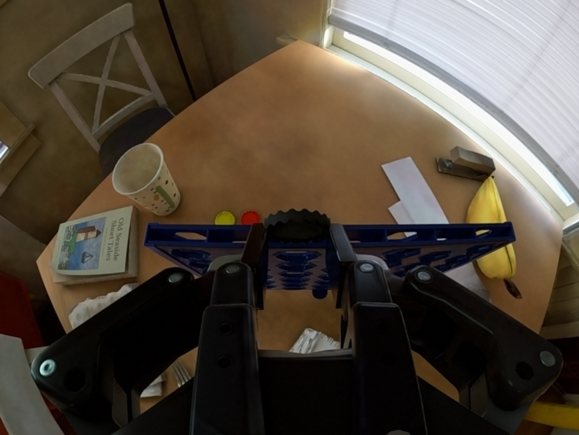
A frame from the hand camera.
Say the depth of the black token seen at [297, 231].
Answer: approx. 0.122 m
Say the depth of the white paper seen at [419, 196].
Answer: approx. 0.425 m
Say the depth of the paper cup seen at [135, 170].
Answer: approx. 0.368 m
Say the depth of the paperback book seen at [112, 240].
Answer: approx. 0.364 m
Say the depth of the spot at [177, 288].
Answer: approx. 0.070 m
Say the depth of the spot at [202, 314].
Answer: approx. 0.075 m
